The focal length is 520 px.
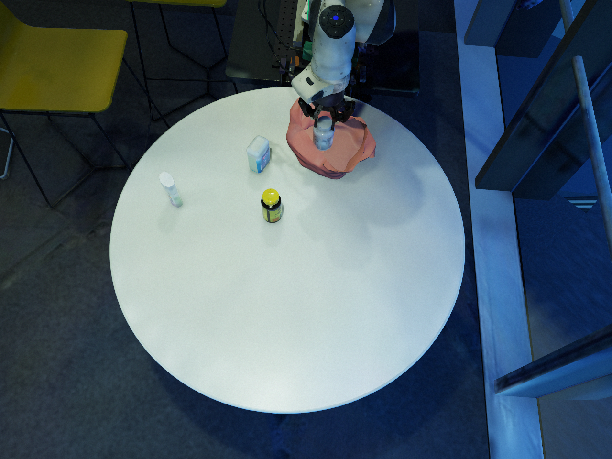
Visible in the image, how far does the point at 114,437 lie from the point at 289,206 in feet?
4.451

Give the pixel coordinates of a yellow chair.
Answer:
(48, 82)

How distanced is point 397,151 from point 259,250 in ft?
1.563

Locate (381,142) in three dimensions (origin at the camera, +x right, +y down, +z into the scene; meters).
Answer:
(0.210, -0.243, 1.453)

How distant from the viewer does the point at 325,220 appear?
1.350 meters

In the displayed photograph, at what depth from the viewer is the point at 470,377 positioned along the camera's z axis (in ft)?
7.349

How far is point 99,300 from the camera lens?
7.648ft

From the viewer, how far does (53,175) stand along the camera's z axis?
102.41 inches

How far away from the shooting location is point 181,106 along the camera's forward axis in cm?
280.4

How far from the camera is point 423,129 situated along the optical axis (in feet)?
9.201

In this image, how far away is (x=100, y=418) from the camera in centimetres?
211.6

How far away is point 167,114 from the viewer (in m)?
2.778

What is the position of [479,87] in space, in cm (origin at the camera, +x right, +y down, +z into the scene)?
(97.6, -79.8, 293.2)

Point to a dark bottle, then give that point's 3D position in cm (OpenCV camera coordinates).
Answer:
(273,211), at (-8.0, -4.5, 127.7)

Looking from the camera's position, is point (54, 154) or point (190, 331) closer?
point (190, 331)

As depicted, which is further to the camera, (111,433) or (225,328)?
(111,433)

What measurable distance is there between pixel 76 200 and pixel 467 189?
1945 millimetres

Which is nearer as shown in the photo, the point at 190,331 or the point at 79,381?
the point at 190,331

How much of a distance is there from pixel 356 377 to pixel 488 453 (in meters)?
1.252
